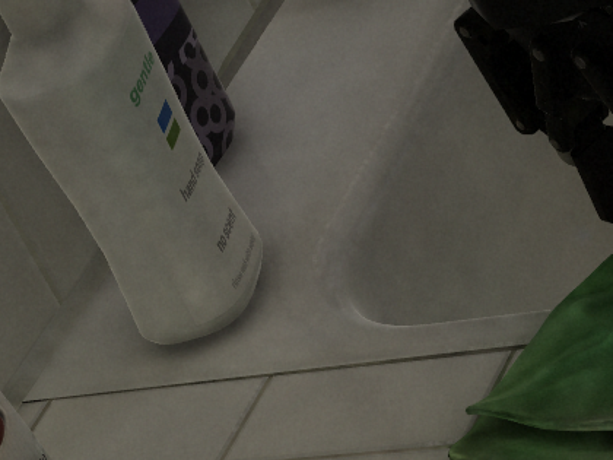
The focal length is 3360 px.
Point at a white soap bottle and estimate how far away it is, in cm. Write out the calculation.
Pixel: (91, 145)
Opposite edges: (61, 189), (188, 120)
Apparent size = √((188 - 61)² + (189 - 120)²) = 145 px
Physical size ≈ 6.2 cm
Depth = focal length · physical size / apparent size = 3360 · 6.2 / 145 = 143.7 cm
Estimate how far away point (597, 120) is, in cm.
138.7
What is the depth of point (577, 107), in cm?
136.8
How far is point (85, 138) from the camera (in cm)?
133.4
